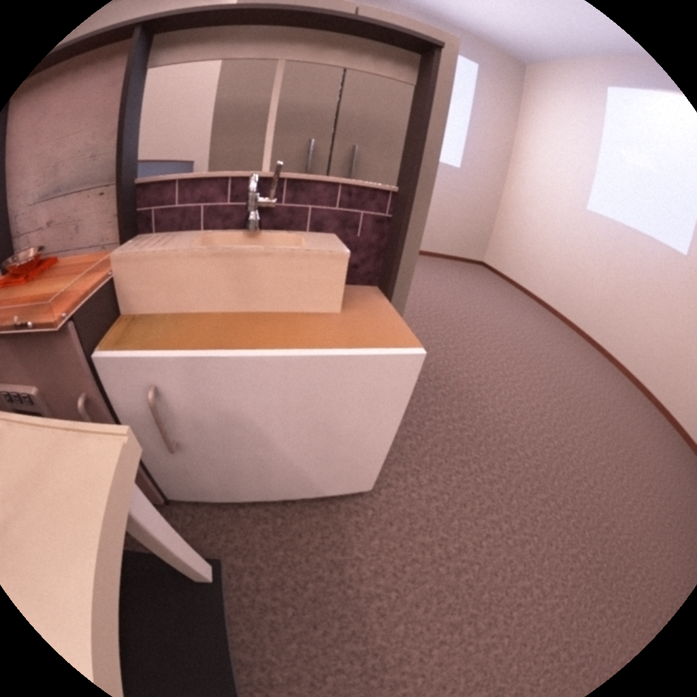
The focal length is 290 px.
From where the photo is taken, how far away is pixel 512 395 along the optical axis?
3.311 feet

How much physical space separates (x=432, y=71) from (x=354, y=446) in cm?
64.4

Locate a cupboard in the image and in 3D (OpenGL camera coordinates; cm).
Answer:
(199, 433), at (-22.2, -12.8, -38.2)

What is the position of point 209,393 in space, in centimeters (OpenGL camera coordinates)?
(-18.0, -5.8, -34.3)

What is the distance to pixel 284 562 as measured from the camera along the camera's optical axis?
451 mm

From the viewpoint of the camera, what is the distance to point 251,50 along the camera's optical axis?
0.263m

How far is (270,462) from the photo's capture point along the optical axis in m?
0.455

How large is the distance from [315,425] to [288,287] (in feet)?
0.680

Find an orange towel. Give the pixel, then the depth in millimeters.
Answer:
(30, 273), 263 millimeters

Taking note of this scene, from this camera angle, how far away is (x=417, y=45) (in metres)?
0.277

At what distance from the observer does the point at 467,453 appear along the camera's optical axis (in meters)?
0.750

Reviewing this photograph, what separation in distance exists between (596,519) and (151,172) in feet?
7.640

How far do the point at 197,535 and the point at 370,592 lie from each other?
366mm

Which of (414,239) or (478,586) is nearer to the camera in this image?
(478,586)

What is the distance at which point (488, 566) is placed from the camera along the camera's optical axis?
1.530ft

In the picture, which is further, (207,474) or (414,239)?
(414,239)

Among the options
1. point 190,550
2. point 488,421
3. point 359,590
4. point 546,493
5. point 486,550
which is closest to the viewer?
point 190,550

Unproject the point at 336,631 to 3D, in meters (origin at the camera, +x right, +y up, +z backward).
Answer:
(-0.021, -0.509, -0.345)

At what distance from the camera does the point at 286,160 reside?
0.545 m

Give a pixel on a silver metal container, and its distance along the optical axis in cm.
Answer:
[36, 252], 29.6 cm
